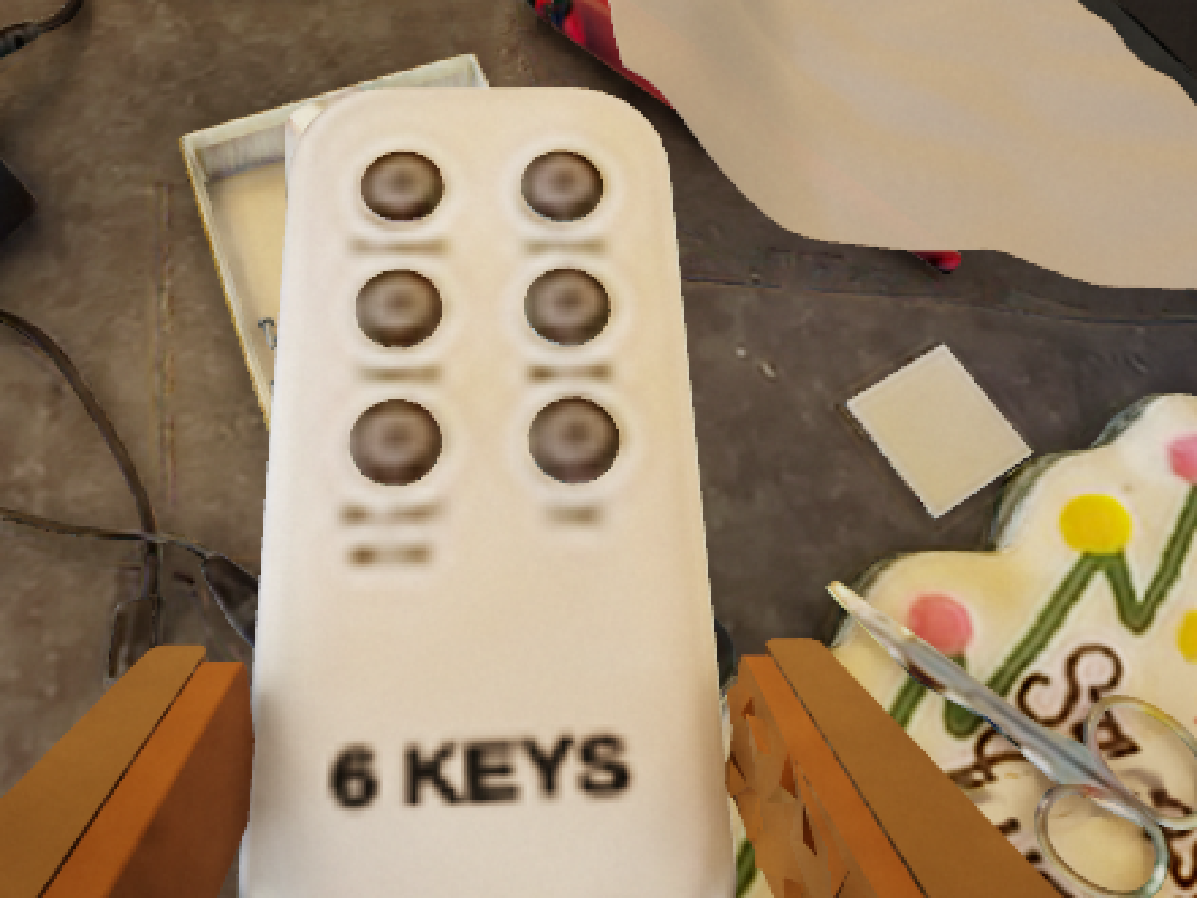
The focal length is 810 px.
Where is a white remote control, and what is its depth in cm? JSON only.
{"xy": [454, 440], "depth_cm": 7.0}
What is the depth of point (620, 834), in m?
0.06
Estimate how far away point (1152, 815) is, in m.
0.17
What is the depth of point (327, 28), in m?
0.24
